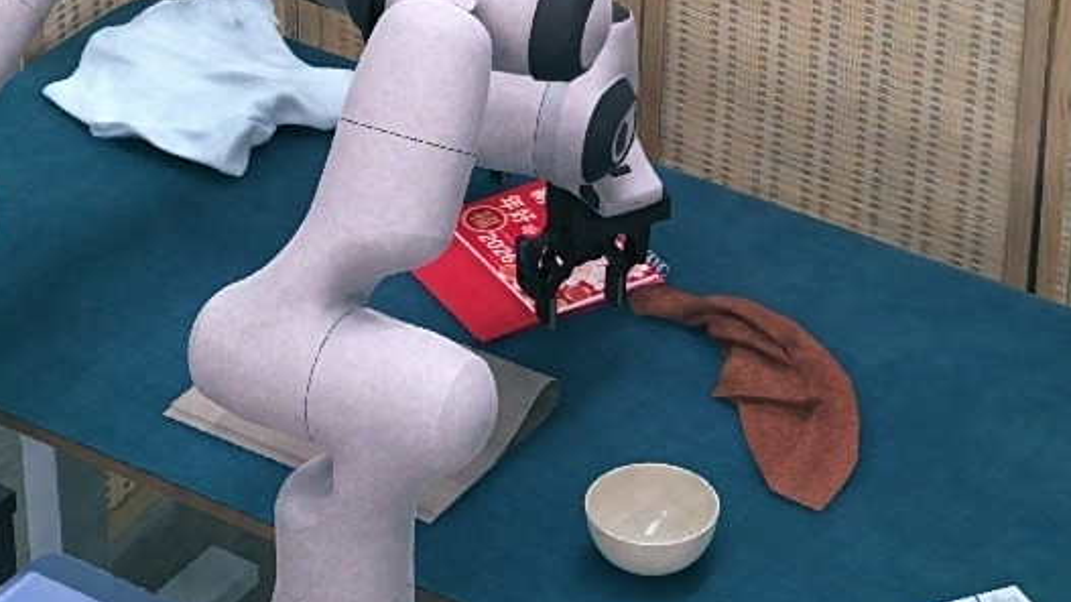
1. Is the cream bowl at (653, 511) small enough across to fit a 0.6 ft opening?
yep
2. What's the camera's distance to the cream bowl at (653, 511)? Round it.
11 ft.
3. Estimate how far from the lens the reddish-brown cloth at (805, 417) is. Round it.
Looks like 11 ft.
